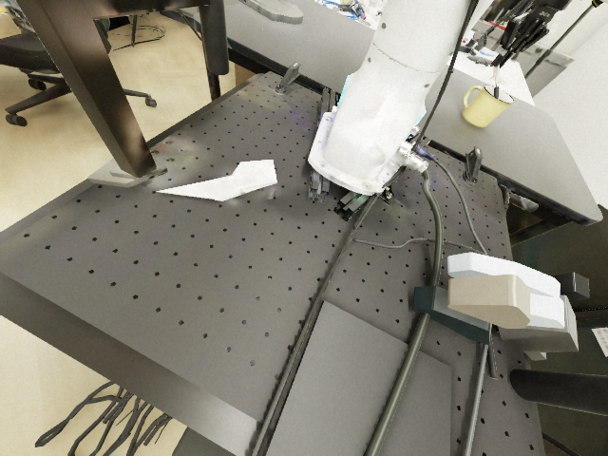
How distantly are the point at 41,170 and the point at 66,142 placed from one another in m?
0.220

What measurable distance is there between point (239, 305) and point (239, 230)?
0.104 meters

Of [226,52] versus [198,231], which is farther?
[226,52]

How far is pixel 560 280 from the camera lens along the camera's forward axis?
0.829ft

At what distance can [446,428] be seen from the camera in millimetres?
222

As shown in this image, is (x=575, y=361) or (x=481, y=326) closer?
(x=481, y=326)

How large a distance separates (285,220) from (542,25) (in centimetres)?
83.5

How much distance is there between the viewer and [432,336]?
0.910 feet

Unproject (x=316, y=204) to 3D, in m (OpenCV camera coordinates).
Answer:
(0.022, -0.040, 0.351)

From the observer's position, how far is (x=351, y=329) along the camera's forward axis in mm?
252

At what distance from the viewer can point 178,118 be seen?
142.3 cm

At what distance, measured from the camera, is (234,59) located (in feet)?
2.154

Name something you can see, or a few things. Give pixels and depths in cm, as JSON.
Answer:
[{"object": "yellow cup", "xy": [474, 114], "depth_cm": 63.7}, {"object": "paper", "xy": [243, 183], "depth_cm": 33.7}]

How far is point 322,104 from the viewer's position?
459mm

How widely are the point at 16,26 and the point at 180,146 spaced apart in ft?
4.194

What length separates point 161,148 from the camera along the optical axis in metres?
0.343

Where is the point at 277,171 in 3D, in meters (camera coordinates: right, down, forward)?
(-0.047, -0.103, 0.371)

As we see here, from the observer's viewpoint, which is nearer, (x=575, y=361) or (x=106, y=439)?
(x=106, y=439)
